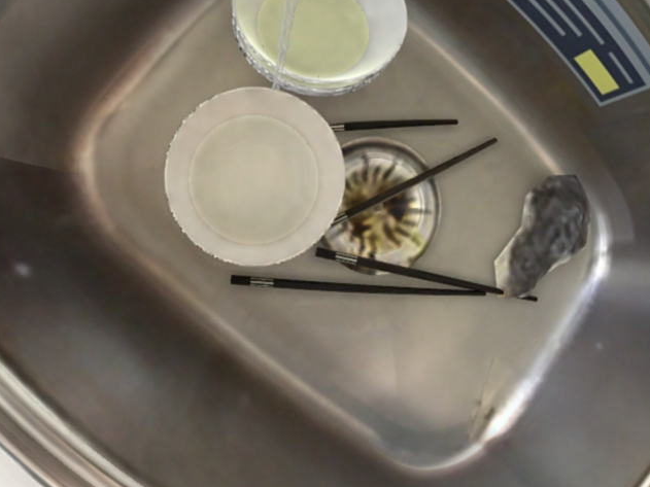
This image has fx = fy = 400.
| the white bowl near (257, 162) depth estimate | 29.1 cm. |
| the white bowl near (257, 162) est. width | 12.5 cm. |
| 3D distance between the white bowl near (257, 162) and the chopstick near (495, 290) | 24.7 cm. |
